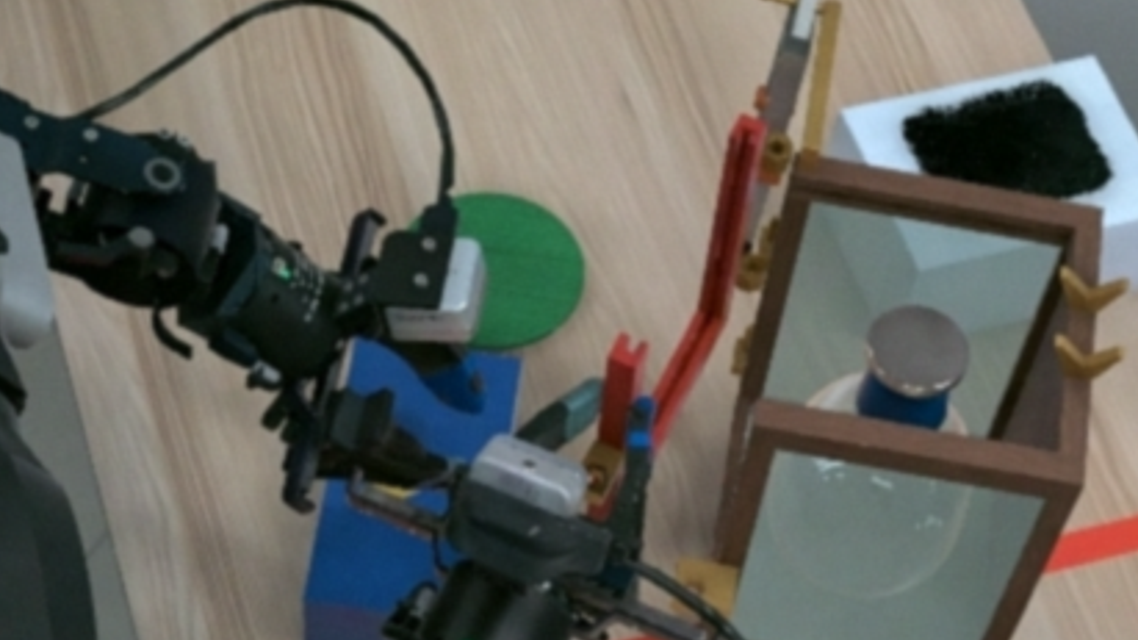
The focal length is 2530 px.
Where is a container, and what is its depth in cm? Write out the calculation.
Position in the image: (912, 380)
Endpoints: (864, 356), (963, 374)
Apparent span = sqrt((963 - 864)^2 + (374 - 356)^2) = 101 px
Real span ≈ 4.5 cm
Depth = focal length * real span / apparent span = 2530 * 4.5 / 101 = 112.7 cm
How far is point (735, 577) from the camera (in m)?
1.15
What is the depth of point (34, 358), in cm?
217.7
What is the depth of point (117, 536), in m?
1.28
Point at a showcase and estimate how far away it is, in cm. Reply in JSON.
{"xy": [934, 558], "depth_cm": 112.0}
